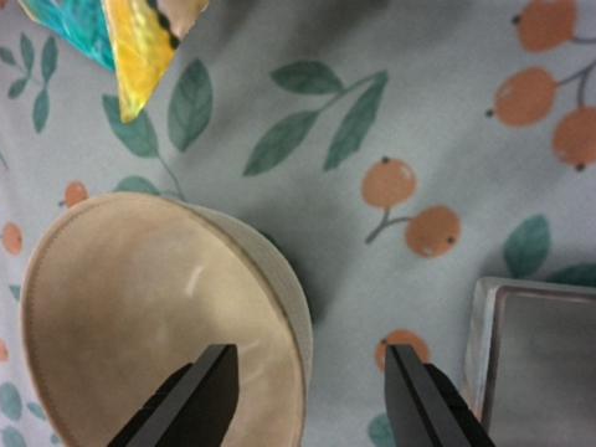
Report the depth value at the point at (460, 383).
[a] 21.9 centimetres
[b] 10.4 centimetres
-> [b]
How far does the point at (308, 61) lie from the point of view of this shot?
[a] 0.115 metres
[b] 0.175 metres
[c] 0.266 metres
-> [a]
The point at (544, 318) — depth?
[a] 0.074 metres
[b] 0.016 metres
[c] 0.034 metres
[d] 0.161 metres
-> [a]
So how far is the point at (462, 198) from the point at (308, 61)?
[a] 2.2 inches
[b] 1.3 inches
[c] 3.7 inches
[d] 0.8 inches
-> [c]
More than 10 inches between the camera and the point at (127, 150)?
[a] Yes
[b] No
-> [b]
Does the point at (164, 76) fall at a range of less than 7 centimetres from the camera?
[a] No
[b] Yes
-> [a]
